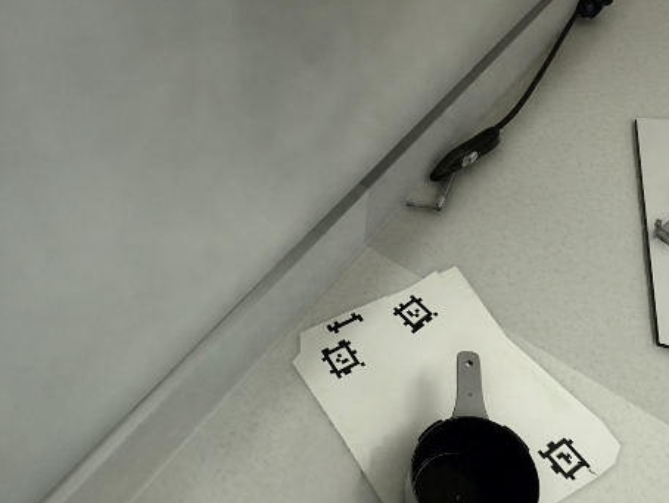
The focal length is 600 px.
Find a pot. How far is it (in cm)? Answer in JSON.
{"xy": [479, 472], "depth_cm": 60.0}
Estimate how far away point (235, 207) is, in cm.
49.2
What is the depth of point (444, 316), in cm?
70.0
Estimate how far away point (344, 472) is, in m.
0.604
